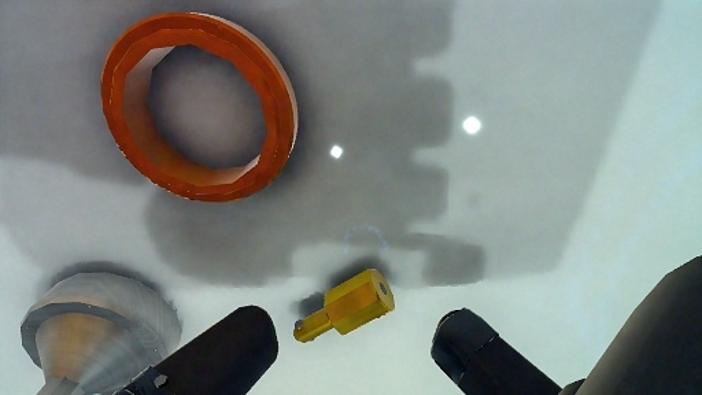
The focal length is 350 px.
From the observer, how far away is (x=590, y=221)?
4.14 inches

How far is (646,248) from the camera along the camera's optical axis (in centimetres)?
11.0

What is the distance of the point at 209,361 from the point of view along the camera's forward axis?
0.080 meters

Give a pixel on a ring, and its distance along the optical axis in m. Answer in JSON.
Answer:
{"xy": [150, 158], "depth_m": 0.085}

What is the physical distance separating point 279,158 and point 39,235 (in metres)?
0.085

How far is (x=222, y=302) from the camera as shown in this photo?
120 mm

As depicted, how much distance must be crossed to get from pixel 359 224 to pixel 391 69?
0.045 m

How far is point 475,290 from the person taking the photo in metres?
0.117

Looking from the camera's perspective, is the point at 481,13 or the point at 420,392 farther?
the point at 420,392

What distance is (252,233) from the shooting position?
0.108 m

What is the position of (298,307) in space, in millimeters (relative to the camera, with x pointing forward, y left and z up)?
(121, 18, -38)

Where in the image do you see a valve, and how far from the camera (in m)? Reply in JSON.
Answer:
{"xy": [353, 295], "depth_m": 0.104}

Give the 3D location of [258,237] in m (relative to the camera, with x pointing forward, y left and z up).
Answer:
(0.108, 0.029, -0.013)

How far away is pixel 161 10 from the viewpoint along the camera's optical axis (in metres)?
0.080

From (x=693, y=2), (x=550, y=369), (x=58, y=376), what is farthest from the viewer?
(x=550, y=369)

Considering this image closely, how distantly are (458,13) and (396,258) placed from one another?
7.0cm

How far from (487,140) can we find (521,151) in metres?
0.010

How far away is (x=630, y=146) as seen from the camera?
3.72 inches
